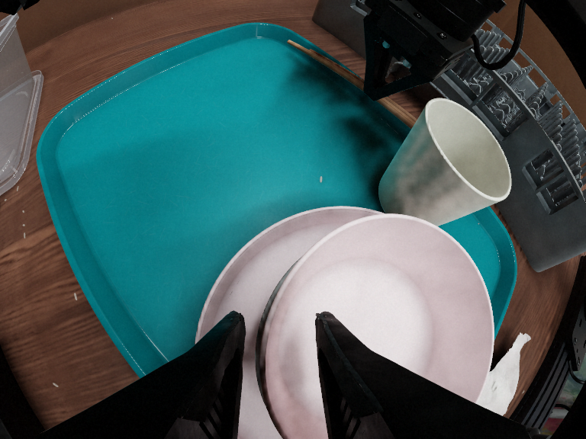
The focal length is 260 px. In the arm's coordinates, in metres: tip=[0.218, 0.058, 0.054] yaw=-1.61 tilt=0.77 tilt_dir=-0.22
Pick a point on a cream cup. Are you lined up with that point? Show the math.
Cream cup: pixel (450, 139)
Spot straight below the gripper: (276, 324)
Offset right in the image ≈ 0.131 m
Offset up in the image ≈ 0.119 m
Image right, in the arm's axes = (cos(yaw), sin(yaw)) = (cos(-1.61), sin(-1.61)) = (-0.039, -0.999)
Image up, in the arm's axes = (-sin(yaw), cos(yaw)) = (0.999, -0.039)
Move = offset right · image right + offset up · image up = 0.131 · (-0.039, -0.999) + 0.119 · (0.999, -0.039) = (0.114, -0.136) m
Goal = tip + move = (0.218, 0.058) + (0.114, -0.136) = (0.332, -0.078) m
Distance to move = √(0.114² + (-0.136)²) = 0.177 m
Lined up (within 0.02 m)? 0.177 ≥ 0.02, so no
